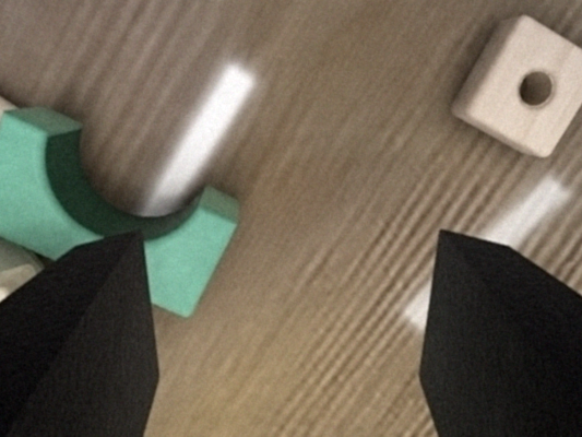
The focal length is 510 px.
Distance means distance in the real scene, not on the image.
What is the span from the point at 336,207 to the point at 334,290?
27 millimetres

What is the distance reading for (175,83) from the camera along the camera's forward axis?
14.3 cm

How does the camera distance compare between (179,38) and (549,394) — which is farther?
(179,38)

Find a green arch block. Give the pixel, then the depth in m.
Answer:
(37, 176), 0.117 m

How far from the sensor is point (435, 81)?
0.490 ft

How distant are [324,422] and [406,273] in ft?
0.191

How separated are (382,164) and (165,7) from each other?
0.248 feet

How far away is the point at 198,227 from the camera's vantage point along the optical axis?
124mm

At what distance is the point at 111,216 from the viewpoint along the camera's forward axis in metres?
0.139

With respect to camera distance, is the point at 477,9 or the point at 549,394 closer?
the point at 549,394

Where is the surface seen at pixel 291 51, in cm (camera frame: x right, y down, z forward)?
(0.0, -4.7, 14.4)

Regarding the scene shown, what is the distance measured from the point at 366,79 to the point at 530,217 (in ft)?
0.223

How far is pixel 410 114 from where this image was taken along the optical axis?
0.495 ft

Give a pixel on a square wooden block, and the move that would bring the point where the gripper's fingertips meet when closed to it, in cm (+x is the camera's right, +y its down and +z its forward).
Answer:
(508, 59), offset (5.7, -5.4, 6.2)

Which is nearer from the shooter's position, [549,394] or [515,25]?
[549,394]

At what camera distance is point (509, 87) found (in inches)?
5.42

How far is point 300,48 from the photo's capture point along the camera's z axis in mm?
144

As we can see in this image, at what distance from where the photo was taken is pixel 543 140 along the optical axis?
142mm

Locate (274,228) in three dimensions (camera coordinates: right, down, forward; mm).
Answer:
(-5, 3, 156)
